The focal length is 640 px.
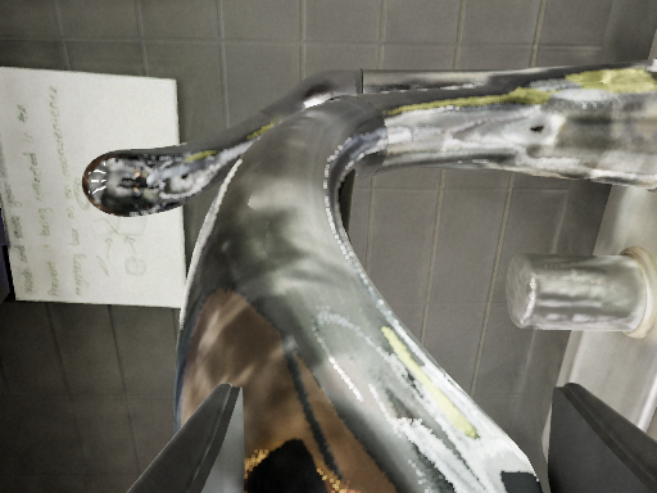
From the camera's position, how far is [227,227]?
11.4 centimetres

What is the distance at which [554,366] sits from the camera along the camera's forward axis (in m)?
0.472

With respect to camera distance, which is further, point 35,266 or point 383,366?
point 35,266

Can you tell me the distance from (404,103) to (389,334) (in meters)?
0.155

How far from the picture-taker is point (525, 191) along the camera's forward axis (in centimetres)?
45.3

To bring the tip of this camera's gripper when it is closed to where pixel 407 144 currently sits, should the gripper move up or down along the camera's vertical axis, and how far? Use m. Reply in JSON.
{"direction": "up", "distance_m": 0.057}

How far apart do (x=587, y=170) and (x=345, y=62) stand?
176 mm

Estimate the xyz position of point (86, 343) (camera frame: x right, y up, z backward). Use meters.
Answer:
(-0.192, -0.077, -0.512)

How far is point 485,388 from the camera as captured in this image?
0.547m

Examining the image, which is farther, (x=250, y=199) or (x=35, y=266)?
(x=35, y=266)

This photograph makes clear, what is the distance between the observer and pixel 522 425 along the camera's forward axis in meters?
0.539

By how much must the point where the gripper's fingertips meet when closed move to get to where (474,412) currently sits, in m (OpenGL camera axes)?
(0.010, 0.001, -0.003)

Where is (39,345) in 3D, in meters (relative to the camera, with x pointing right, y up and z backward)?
(-0.230, -0.079, -0.512)

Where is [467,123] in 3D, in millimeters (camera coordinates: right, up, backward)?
(54, 48, -251)

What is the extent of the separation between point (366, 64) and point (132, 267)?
0.732ft

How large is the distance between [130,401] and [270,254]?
19.20 inches

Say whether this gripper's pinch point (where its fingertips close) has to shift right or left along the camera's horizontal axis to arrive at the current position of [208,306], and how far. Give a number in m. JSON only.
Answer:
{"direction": "left", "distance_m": 0.027}

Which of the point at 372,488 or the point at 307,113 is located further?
the point at 307,113

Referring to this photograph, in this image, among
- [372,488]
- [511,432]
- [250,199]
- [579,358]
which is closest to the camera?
[372,488]

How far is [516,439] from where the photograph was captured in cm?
55.5

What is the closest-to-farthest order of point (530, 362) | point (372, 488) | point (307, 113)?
1. point (372, 488)
2. point (307, 113)
3. point (530, 362)

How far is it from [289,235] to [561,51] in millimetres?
356

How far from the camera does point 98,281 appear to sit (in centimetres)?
48.1

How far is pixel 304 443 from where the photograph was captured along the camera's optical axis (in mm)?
74

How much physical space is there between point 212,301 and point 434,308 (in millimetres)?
416

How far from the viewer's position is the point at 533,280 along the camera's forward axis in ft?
1.093

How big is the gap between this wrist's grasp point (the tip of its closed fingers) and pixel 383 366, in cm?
0.8
